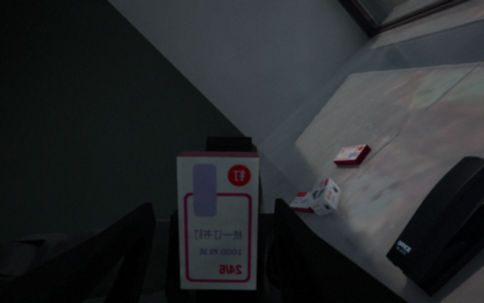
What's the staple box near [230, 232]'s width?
38 millimeters

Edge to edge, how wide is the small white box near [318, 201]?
59 millimeters

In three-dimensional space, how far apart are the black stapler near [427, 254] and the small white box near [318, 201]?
213 millimeters

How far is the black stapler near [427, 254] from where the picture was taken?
233 millimeters

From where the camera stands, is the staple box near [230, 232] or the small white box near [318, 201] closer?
The staple box

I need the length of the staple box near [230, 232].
69 millimeters

